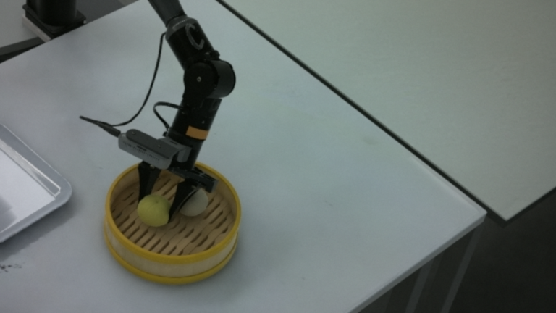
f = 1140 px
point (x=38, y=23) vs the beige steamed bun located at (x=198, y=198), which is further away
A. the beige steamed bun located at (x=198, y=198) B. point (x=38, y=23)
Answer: B
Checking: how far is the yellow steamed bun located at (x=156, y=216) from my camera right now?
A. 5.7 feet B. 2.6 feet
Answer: A
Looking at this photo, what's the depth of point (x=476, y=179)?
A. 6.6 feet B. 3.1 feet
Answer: A
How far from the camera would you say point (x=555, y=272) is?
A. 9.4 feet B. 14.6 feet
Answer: A
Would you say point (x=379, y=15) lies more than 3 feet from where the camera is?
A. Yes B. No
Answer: A
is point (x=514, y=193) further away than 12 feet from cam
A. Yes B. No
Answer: B
